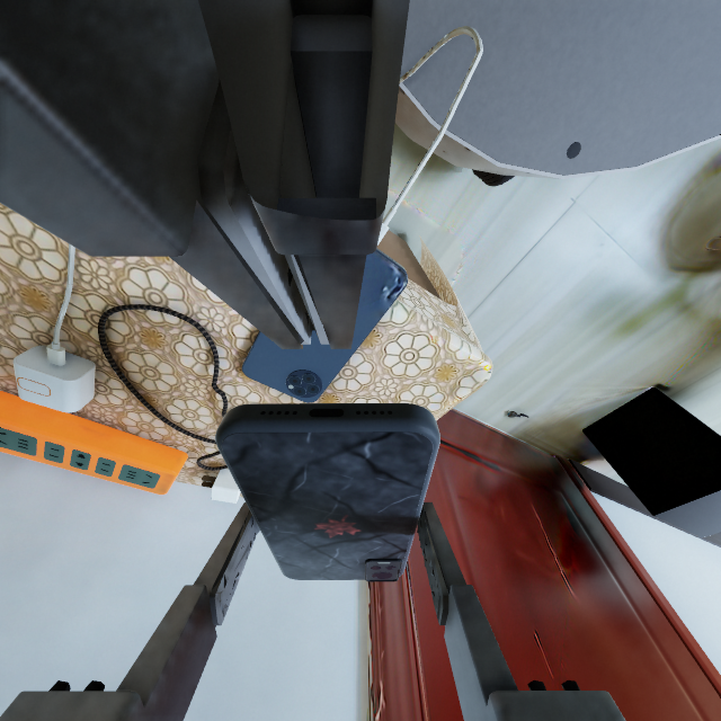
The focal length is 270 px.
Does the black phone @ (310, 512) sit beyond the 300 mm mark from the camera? nope
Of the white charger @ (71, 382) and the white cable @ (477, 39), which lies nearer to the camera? The white cable is in front.
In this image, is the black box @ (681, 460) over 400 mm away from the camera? yep
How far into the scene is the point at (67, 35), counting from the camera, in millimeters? That's 11 mm.
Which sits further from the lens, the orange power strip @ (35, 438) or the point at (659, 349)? It would be the point at (659, 349).
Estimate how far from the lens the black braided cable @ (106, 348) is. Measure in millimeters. The camera is 220 mm from the black braided cable @ (106, 348).
